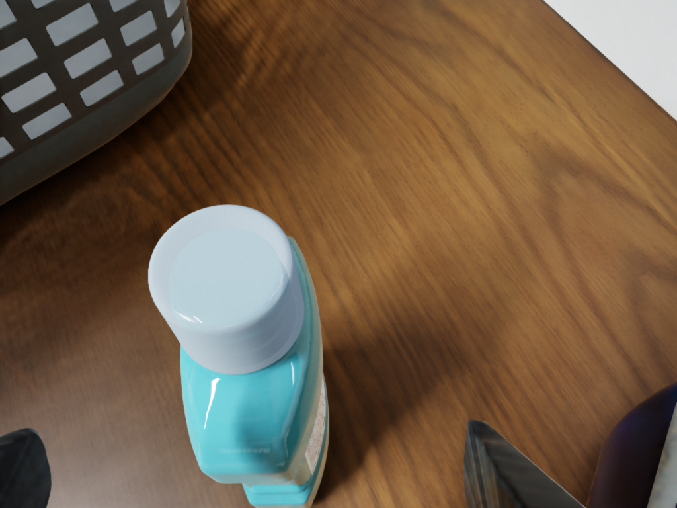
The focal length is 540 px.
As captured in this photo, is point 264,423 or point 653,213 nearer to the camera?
point 264,423

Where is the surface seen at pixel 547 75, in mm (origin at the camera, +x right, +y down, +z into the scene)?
(152, -130, 395)

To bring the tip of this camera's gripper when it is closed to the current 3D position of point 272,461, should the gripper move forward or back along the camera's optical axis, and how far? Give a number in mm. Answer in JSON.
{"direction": "forward", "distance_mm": 47}

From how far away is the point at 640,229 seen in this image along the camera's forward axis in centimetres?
32.9

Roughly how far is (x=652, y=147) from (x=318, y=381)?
12.29 inches

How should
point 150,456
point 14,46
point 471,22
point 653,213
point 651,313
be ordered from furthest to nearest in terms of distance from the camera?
point 471,22
point 14,46
point 653,213
point 651,313
point 150,456

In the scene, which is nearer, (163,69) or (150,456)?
(150,456)

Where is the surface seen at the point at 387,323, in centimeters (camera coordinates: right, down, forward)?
(2.7, 3.8, 30.0)

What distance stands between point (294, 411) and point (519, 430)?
168mm

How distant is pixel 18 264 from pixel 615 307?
0.34m

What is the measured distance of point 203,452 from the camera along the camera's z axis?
5.65 inches

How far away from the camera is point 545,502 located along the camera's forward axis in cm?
6.2

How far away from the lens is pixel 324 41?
0.41 m

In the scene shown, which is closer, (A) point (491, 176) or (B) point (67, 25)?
(A) point (491, 176)

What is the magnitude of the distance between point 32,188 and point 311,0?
10.04 inches

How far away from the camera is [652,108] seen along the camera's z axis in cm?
37.8

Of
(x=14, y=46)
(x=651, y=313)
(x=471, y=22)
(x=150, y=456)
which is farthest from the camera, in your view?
(x=471, y=22)

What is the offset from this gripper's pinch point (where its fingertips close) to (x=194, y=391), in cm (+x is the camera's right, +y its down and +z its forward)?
(-2.3, 0.0, 4.8)

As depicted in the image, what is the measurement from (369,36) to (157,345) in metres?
0.28

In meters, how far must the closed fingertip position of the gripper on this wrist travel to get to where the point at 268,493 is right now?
0.14

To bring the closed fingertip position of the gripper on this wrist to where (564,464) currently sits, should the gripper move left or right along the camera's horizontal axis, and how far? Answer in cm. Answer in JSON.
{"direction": "right", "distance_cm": 12.6}

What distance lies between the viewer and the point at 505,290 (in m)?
0.31

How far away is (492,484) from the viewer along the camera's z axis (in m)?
0.07

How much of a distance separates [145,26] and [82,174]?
0.12m

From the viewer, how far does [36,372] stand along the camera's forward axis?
0.943ft

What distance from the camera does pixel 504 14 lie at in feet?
1.41

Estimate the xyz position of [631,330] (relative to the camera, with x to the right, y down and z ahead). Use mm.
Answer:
(160, 42, 296)
